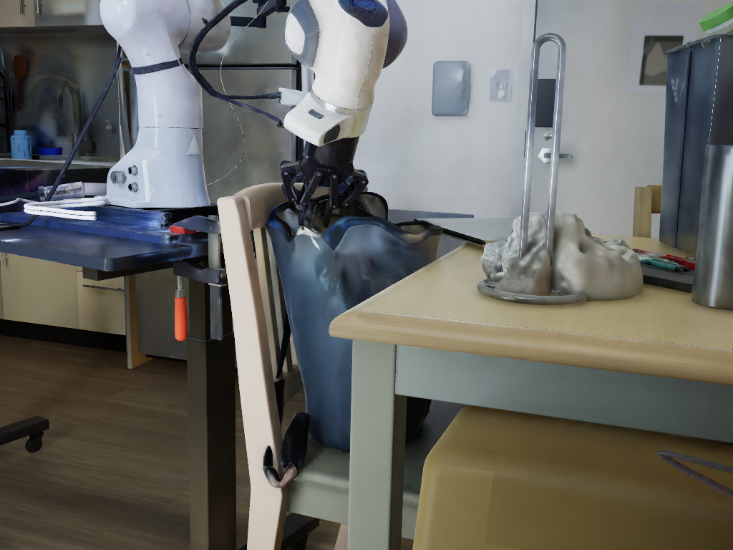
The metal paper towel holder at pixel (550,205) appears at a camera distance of 0.91 m.
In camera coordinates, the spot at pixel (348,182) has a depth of 1.43 m.
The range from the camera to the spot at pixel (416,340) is 0.79 m.
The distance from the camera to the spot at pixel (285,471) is 1.09 m.
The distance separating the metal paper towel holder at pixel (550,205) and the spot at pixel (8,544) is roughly 1.53 m.
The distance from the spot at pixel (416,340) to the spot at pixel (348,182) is 0.69 m.
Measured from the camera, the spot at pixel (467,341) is 0.77 m away.
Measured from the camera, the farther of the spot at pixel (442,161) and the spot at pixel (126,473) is the spot at pixel (442,161).
